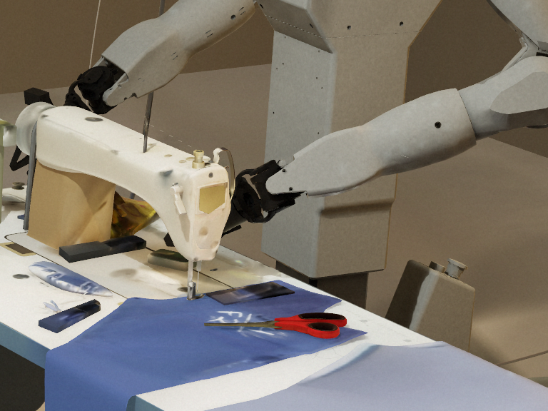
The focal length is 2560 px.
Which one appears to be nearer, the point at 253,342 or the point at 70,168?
the point at 253,342

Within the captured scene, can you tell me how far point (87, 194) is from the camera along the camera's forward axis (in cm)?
411.1

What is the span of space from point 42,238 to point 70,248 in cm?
8.2

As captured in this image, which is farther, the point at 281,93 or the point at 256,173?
the point at 281,93

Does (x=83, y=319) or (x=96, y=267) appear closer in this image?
(x=83, y=319)

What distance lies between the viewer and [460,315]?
451.3 cm

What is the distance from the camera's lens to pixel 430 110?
3.951 meters

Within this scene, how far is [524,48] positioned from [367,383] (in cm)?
65.3

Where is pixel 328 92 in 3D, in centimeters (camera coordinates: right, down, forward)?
(8.9, -18.4, 416.8)

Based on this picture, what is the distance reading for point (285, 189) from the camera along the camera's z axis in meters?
3.946

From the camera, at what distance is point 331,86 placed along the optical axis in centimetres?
416.3

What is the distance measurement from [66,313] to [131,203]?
0.531 meters

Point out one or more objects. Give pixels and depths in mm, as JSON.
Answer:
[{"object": "red scissors", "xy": [325, 327], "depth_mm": 3839}, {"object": "cream sewing machine", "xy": [104, 148], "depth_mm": 4000}]

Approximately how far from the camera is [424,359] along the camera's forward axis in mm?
3751

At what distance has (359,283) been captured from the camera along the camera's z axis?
4.347 m

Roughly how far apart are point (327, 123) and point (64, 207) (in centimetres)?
45.0

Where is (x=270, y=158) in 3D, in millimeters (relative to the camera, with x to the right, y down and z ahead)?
(-5, -80, 4331)

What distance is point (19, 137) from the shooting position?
4.205 m
